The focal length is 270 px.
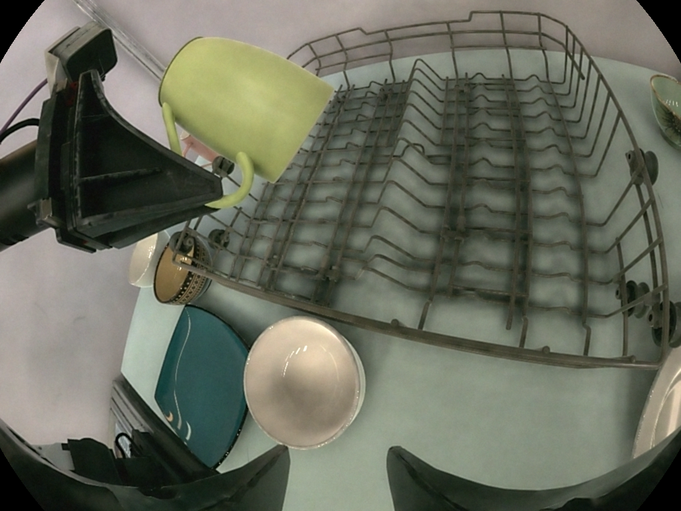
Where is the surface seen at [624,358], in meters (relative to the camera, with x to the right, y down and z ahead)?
(0.151, 0.055, 0.078)

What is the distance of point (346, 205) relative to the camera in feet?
1.02

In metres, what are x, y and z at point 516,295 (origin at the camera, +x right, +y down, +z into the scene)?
(0.144, 0.032, 0.186)

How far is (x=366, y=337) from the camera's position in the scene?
24.1cm

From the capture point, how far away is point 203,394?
11.27 inches

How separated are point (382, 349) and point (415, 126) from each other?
9.26 inches

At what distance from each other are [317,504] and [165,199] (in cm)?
29.1

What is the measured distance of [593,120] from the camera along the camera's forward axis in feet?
0.67

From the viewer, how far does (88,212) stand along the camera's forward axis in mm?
89

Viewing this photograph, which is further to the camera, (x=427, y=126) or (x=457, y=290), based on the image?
(x=427, y=126)

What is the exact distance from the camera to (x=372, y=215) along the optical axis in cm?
29.1

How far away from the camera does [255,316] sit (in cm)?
30.6

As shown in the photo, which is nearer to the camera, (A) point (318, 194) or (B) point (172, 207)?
(B) point (172, 207)

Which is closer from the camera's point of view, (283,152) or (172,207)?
(172,207)

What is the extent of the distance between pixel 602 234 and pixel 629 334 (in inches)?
3.83

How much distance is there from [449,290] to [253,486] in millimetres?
203

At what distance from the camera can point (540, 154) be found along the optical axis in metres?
0.23
